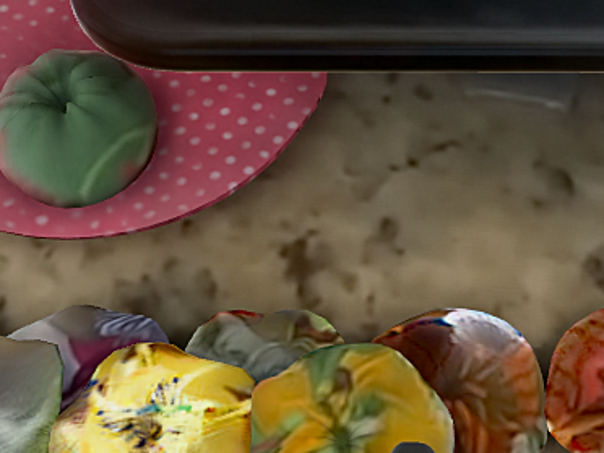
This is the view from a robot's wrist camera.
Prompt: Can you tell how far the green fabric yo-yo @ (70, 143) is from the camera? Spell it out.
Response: One hundred ninety-seven millimetres

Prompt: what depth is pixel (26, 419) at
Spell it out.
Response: One hundred sixty-eight millimetres

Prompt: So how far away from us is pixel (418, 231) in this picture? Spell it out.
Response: One hundred ninety-seven millimetres

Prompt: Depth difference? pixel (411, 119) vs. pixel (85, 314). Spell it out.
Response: Twenty-eight millimetres

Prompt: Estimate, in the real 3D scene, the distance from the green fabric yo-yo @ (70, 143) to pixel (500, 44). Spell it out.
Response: Ninety-nine millimetres

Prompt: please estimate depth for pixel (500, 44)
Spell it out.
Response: One hundred thirty-seven millimetres

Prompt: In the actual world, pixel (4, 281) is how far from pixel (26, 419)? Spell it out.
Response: Thirty-nine millimetres

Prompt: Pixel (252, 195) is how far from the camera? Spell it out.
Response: Two hundred five millimetres

